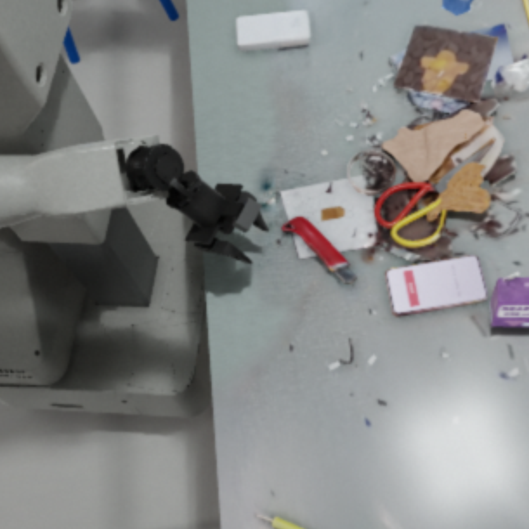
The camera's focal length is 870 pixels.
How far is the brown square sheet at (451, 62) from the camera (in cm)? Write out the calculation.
Real size ~ 15.9 cm
Endpoints: (404, 54), (489, 70)
Apparent size = sqrt((489 - 404)**2 + (70 - 54)**2) = 86 px
Distance from the camera = focal length * real size / apparent size = 870 * 15.9 / 86 = 160.8 cm
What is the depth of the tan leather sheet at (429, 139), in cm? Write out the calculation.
Real size ~ 14.6 cm
Endpoints: (401, 164), (464, 109)
Apparent size = sqrt((464 - 401)**2 + (164 - 109)**2) = 84 px
Distance from the camera = focal length * real size / apparent size = 870 * 14.6 / 84 = 151.2 cm
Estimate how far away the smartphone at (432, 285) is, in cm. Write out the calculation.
Real size ~ 15.3 cm
Endpoints: (388, 293), (483, 277)
Apparent size = sqrt((483 - 388)**2 + (293 - 277)**2) = 96 px
Distance from the camera = focal length * real size / apparent size = 870 * 15.3 / 96 = 138.7 cm
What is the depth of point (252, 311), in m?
1.385
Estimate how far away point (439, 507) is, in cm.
122.5
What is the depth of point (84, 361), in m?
1.858
